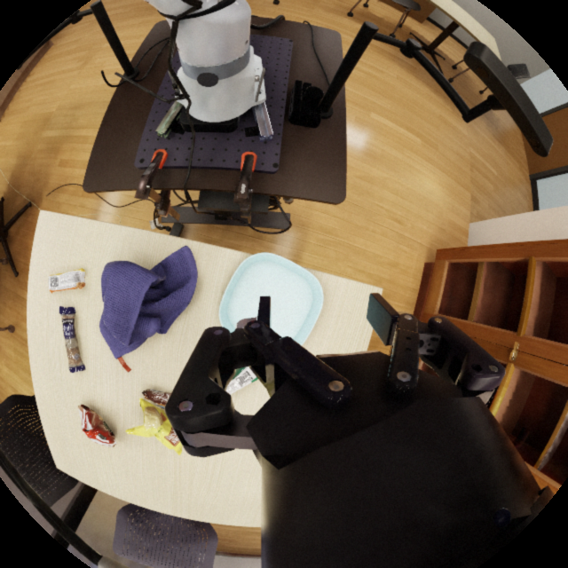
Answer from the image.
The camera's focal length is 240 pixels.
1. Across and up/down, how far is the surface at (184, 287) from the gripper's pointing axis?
Left 20.7cm; down 8.2cm
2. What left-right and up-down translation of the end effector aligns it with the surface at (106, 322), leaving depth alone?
Left 33.7cm; down 10.9cm
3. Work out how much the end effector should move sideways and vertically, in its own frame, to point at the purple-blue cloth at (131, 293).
Left 27.9cm; down 6.3cm
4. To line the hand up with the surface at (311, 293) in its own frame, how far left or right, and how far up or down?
Right 4.2cm; down 11.4cm
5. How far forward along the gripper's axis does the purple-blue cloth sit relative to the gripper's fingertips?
17.5cm
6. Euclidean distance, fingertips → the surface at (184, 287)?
33.5cm
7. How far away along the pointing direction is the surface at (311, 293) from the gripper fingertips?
28.9cm
